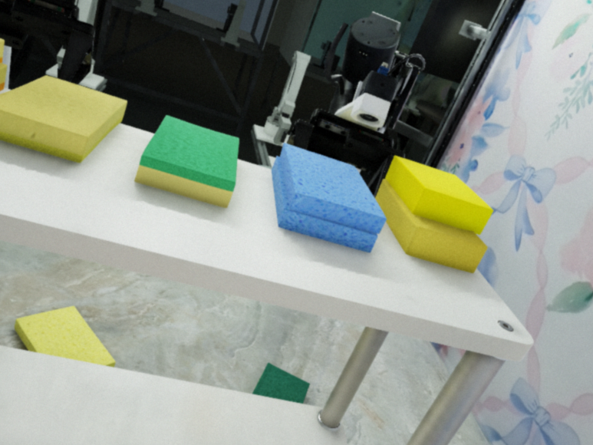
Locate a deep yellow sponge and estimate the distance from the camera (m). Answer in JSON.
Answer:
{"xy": [427, 239], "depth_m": 0.386}

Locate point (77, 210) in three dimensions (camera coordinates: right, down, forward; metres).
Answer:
(-0.125, -0.007, 0.277)

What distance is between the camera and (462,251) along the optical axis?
39.5 centimetres

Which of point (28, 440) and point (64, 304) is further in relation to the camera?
point (64, 304)

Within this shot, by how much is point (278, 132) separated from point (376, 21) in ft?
3.149

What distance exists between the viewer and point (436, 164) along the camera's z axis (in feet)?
3.946

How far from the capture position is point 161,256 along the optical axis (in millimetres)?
268

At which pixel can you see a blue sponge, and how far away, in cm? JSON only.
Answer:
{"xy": [330, 199], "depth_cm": 35.5}

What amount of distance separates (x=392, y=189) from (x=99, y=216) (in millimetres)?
269

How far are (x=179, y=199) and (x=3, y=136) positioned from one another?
0.393 ft

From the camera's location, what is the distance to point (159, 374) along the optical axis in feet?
2.134

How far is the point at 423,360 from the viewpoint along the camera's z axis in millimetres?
898

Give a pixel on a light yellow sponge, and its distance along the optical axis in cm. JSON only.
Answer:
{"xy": [54, 103], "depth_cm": 35.5}

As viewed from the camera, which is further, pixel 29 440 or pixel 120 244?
pixel 29 440

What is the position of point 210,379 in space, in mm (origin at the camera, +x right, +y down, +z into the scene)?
(-120, 219, 675)

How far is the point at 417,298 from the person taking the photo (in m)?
0.329

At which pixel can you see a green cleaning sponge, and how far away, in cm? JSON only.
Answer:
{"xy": [213, 167], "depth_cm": 35.3}

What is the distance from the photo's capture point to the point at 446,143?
117.9 centimetres

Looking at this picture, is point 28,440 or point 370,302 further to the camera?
point 28,440

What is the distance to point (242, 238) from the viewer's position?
0.318 m

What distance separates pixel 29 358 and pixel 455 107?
100.1 centimetres
